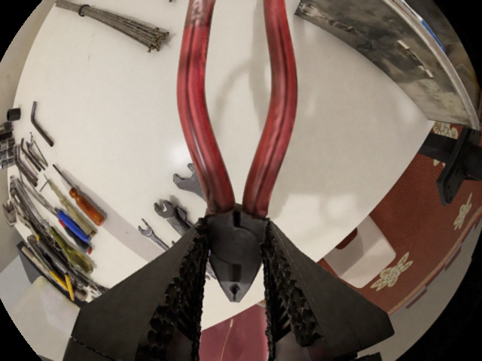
- How much distance separates the camera from the olive handled screwdriver at (77, 261)? Give it in millimeters.
- 210 mm
- Forward gap along the tool axis between gripper tips and the wrench at (166, 213)? Give it in millimeters.
- 68 mm
- Forward gap along the tool axis between gripper tips and the orange screwdriver at (96, 214)? Give it in millimeters.
- 67 mm
- need to line up on the olive handled screwdriver at (77, 261), how much each way
Give it in millimeters.
- left: 279 mm; down: 155 mm
- What's the lateral misalignment of the wrench at (166, 213) relative to the jaws? Give it in millimeters.
- left: 76 mm
- Should you shift left or right to be lined up with the orange screwdriver at (96, 214)?
- left
